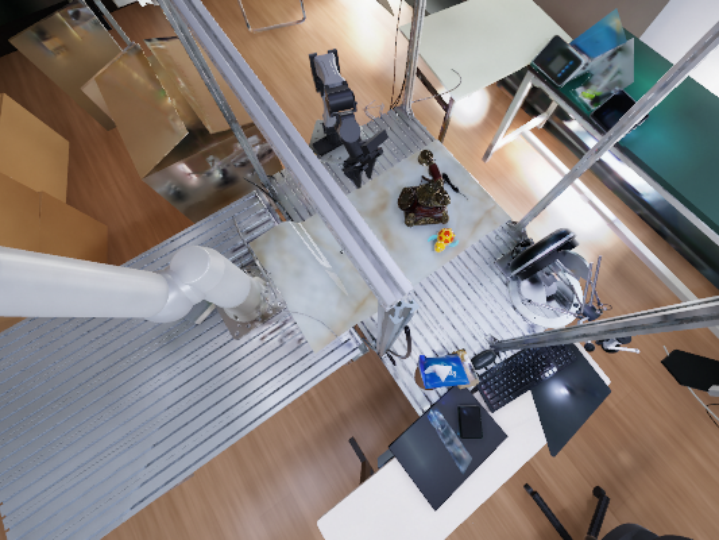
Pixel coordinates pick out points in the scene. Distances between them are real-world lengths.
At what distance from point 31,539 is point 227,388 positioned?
66.9 cm

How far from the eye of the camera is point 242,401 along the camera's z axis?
1.040 metres

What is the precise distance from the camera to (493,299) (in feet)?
3.901

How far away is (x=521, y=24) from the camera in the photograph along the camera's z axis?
1676 millimetres

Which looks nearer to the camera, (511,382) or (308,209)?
(511,382)

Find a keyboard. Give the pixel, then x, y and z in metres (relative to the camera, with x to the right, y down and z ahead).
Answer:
(524,367), at (0.600, 0.355, 1.078)

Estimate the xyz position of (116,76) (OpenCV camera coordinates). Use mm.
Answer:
(-1254, -1003, 1628)

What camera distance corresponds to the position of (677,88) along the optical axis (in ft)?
4.831

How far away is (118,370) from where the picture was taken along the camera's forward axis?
108.9 centimetres

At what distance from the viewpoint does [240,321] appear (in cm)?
110.4

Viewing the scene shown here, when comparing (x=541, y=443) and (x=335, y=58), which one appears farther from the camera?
(x=541, y=443)

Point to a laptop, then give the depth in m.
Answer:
(424, 454), 1.008 m

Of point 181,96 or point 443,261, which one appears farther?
point 181,96

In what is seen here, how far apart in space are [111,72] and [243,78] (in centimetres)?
189.6

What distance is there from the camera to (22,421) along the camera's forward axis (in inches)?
41.77

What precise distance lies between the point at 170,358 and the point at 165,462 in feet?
1.055

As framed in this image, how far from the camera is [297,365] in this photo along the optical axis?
106.9 cm

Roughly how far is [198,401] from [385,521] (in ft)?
2.401

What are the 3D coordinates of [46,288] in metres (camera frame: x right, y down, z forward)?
(-0.511, 0.030, 0.519)
